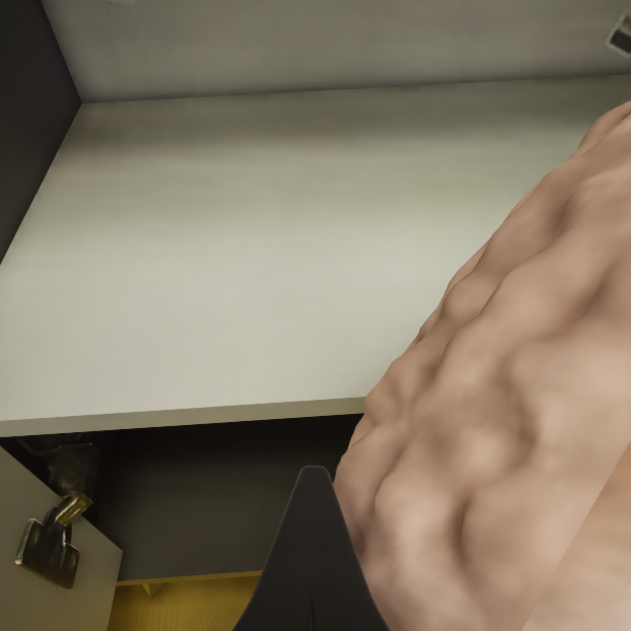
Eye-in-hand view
What distance is the spot at 271,160 from the camera at? In m, please.
0.337
Estimate depth: the spot at 205,102. In m, please.
0.391
What is the distance between the spot at 205,102 and the spot at 623,56, measured point to point? In m, please.
0.333
